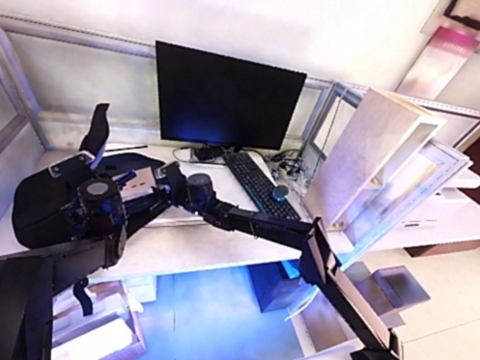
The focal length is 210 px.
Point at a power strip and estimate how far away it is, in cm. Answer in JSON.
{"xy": [299, 180], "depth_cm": 100.9}
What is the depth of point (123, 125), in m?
0.863
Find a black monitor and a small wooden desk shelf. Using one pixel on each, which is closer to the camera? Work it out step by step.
Black monitor: pixel (249, 104), depth ≈ 82.3 cm
Small wooden desk shelf: pixel (381, 153), depth ≈ 62.4 cm
Compare the depths: 62.4 < 82.3
Closer to the camera: small wooden desk shelf
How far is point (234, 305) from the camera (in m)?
1.325
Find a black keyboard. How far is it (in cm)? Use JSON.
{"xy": [246, 166], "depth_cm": 94.8}
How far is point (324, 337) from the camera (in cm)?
116.8
